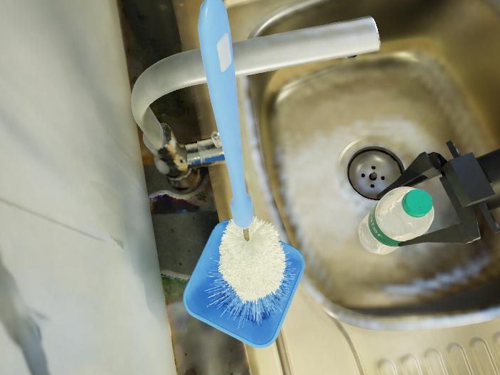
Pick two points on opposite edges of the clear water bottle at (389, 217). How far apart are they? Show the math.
Actual size ≈ 5.3 cm
Endpoints: (377, 203), (409, 239)
Apparent size = sqrt((409 - 377)^2 + (239 - 203)^2) = 48 px
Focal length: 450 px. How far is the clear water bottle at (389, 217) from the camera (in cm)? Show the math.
Distance from the camera = focal length * actual size / apparent size = 450 * 5.3 / 48 = 49.7 cm
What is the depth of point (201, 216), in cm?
49.3
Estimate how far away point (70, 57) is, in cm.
35.0
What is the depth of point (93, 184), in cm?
33.2
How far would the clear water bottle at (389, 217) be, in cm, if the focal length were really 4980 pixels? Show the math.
Distance from the camera = focal length * actual size / apparent size = 4980 * 5.3 / 48 = 549.9 cm
